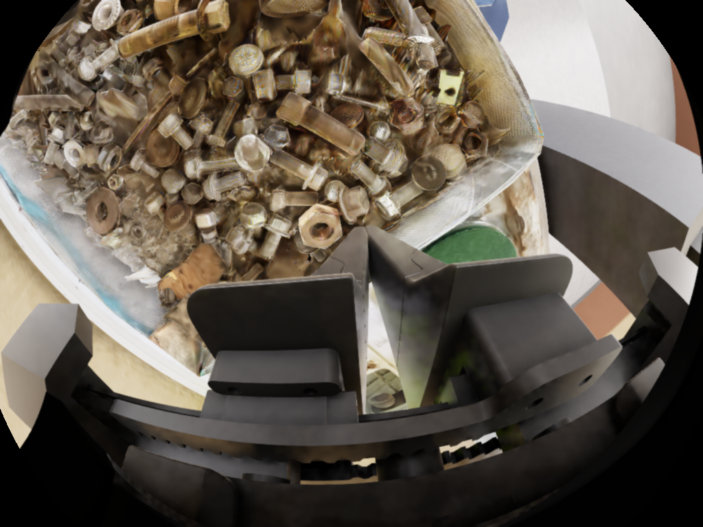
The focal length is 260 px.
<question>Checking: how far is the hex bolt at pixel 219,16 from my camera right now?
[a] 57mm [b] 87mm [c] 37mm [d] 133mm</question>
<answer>[a]</answer>
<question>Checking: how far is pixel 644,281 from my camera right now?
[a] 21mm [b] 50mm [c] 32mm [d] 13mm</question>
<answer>[c]</answer>
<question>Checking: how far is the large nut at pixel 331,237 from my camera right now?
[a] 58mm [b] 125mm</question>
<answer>[b]</answer>
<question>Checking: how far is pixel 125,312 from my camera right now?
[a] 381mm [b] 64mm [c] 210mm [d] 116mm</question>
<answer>[d]</answer>
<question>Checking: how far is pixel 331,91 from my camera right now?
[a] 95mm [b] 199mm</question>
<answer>[a]</answer>
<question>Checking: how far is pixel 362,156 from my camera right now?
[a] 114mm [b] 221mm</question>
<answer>[a]</answer>
